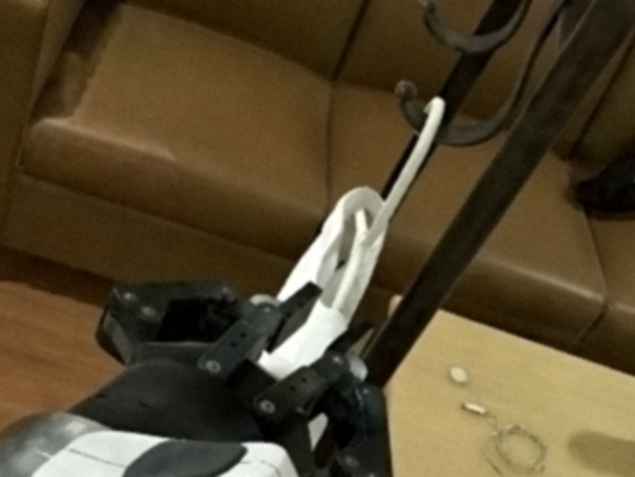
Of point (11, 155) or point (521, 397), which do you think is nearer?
point (521, 397)

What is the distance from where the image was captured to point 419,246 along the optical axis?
1.942 metres

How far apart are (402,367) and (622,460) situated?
39.9cm

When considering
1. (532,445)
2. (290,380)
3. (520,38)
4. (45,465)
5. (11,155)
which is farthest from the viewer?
(520,38)

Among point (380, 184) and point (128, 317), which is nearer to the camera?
point (128, 317)

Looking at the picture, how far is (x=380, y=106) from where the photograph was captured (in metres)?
2.258

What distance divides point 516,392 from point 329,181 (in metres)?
0.555

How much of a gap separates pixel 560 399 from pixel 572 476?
0.157 m

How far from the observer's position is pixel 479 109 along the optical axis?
234.6 centimetres

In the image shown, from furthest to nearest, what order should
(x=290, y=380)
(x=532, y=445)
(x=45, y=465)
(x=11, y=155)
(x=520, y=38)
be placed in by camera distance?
(x=520, y=38), (x=11, y=155), (x=532, y=445), (x=290, y=380), (x=45, y=465)

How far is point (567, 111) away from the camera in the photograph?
438 millimetres

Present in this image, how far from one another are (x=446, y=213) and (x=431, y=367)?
0.413m

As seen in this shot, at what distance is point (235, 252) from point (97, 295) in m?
0.371

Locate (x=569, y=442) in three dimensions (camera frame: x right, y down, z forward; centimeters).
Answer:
(41.6, 33.7, 169.9)

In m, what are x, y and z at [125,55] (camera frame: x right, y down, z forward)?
(-0.390, -0.371, 2.038)

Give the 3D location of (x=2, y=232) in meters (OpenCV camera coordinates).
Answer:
(-0.629, -0.012, 1.985)

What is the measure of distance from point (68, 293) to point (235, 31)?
682mm

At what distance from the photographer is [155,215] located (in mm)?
1925

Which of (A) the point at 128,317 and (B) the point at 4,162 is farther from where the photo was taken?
(B) the point at 4,162

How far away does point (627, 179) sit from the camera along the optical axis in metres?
2.213

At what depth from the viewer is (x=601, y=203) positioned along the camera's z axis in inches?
86.81

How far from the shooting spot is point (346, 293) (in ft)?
1.868

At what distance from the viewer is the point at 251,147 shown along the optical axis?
6.407ft
